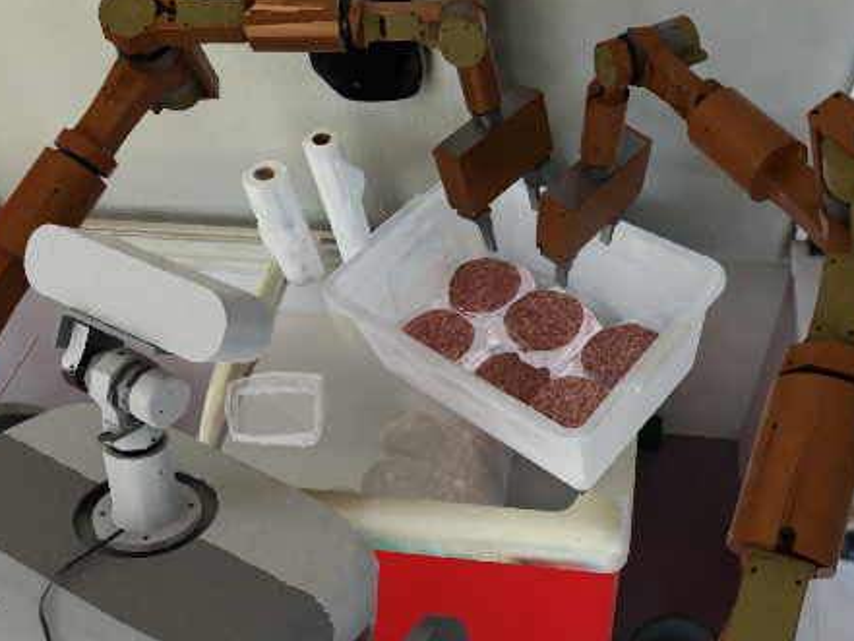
In the real world, how wide is the translucent plastic container @ x=262, y=396?
0.15 meters
Compute the depth of the translucent plastic container @ x=262, y=396 in camera coordinates.
1.27 meters
What's the z-distance of the tall white plastic bag roll @ x=345, y=210 from the camera?
1.29 meters
